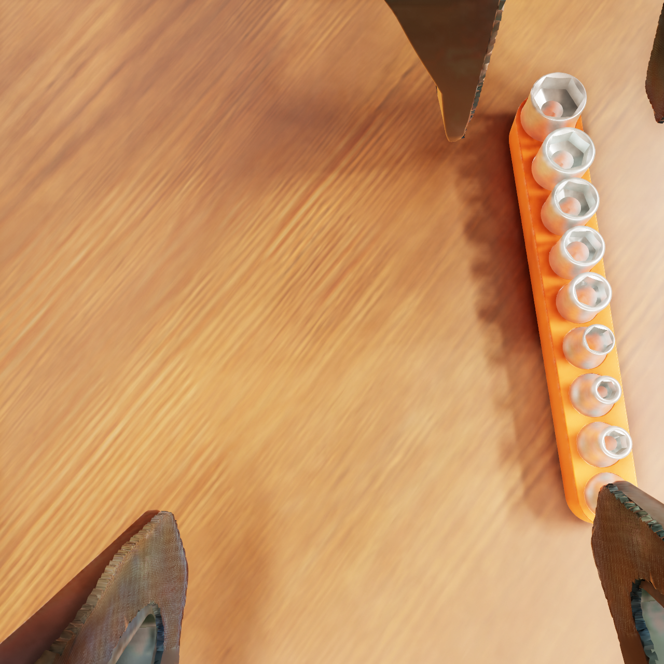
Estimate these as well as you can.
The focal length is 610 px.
Q1. According to the camera on the gripper, do we move up or down to point at the spot at column 270, row 547?
A1. Down.

Q2. What distance along the pointing axis separates the jaws from the metal socket at column 543, row 108, in cm?
A2. 11.7 cm.

Q3. What do the fingertips have to move, sideways, up/down and forward/back, to reach the spot at column 207, row 74, in cm?
A3. Left 5.1 cm, up 5.1 cm and forward 14.8 cm.

Q4. How far across, left or right, is the metal socket at column 543, row 108 from the jaws, in cm?
A4. Right 5.2 cm.

Q5. Based on the hand-eye camera, up or down to aim at the metal socket at column 543, row 108?
A5. Up.

Q6. What is the forward (approach-axis) distance from the jaw tips to the spot at column 270, row 547, in cm?
A6. 4.7 cm.

Q7. Camera view: the spot at column 270, row 547 left or right of the gripper?
A7. Left.

